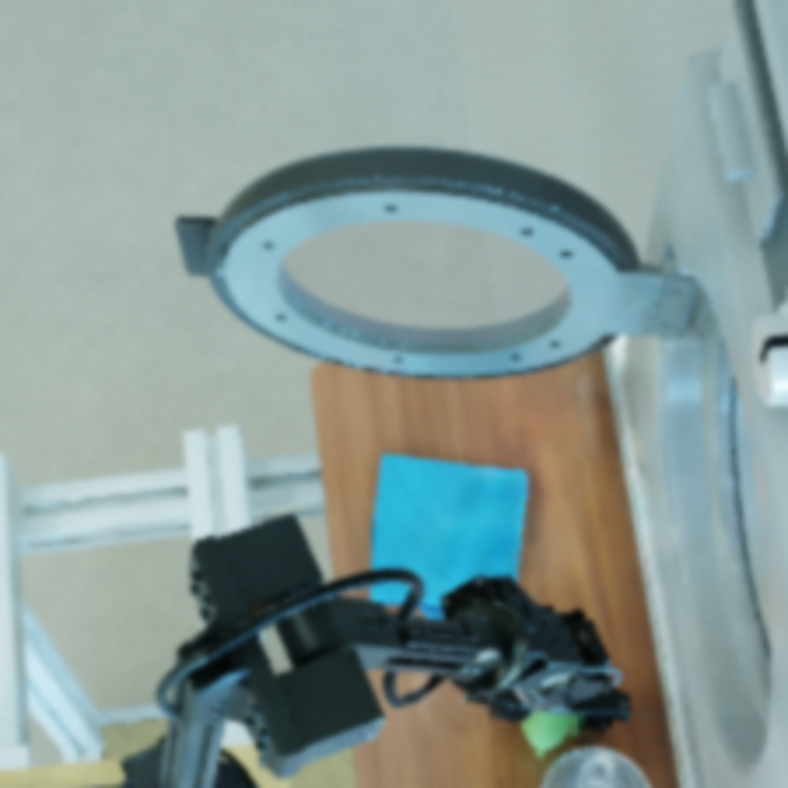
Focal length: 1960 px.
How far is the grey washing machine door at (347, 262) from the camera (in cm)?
113.8
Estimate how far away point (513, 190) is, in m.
1.009
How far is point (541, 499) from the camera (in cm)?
130.7
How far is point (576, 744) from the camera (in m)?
1.249
